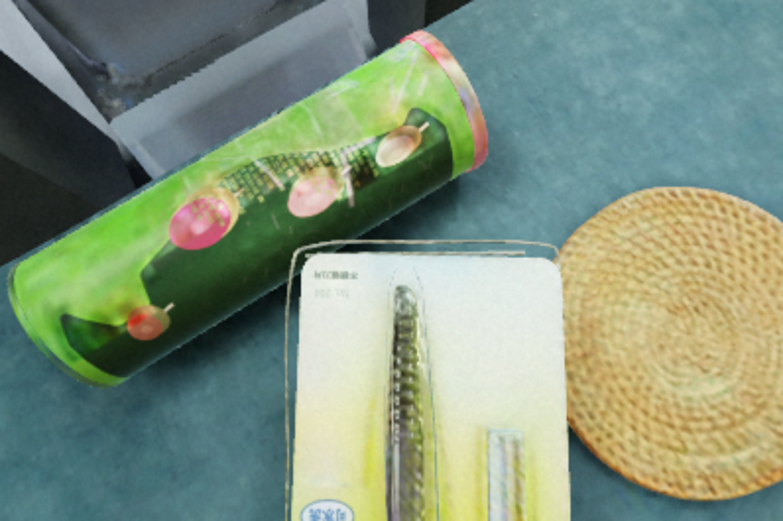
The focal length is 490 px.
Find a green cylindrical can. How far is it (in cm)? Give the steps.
Location: (187, 242)
Endpoints: (34, 343), (471, 88)
Span in pixels = √((471 - 34)² + (343 - 88)²) = 506 px
Actual span ≈ 20.4 cm
Depth = focal length × actual span / span in pixels = 490 × 20.4 / 506 = 19.8 cm
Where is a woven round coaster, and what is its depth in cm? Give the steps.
Location: (709, 347)
Endpoints: (702, 189), (716, 500)
Span in pixels = √((716 - 702)² + (500 - 189)²) = 311 px
Actual span ≈ 15.8 cm
Depth = focal length × actual span / span in pixels = 490 × 15.8 / 311 = 24.9 cm
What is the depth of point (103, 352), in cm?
20.0
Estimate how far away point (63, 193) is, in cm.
44.5
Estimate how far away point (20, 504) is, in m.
0.24
